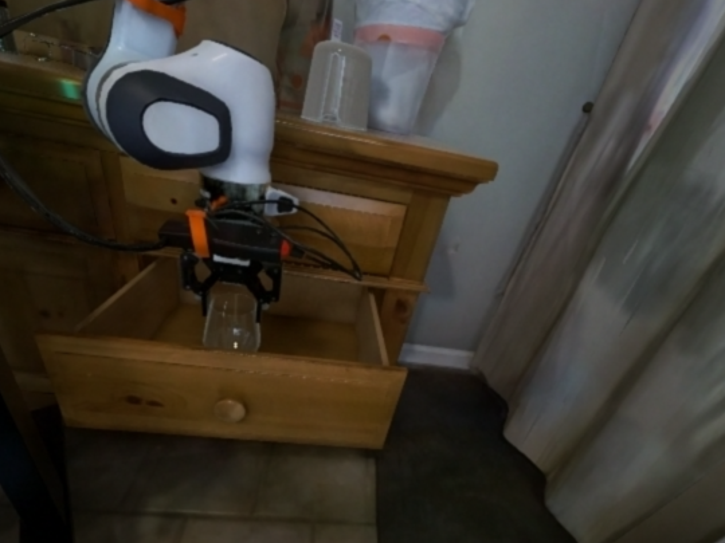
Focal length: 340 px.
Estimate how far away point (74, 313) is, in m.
0.76
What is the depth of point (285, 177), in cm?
62.5
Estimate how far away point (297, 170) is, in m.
0.62
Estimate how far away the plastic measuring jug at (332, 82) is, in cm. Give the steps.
Physical span: about 11.2 cm
Endpoints: (308, 78), (370, 90)
Span in the image = sqrt((370 - 308)^2 + (90 - 78)^2) = 63 px
Distance from the camera = focal length * physical span / span in the image = 340 * 11.2 / 63 = 60.4 cm
